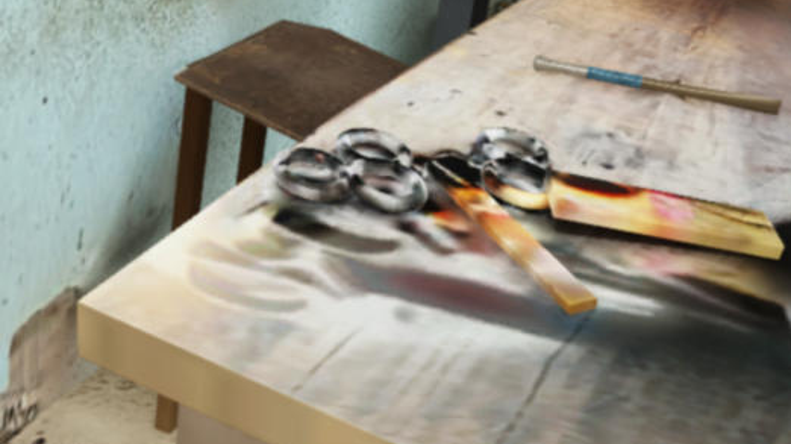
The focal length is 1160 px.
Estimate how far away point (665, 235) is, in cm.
66.8
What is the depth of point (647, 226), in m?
0.664
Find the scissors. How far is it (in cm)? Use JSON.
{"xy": [367, 196], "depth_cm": 65.0}
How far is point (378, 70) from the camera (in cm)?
164.4
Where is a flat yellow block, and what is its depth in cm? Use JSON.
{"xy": [658, 211], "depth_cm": 67.5}
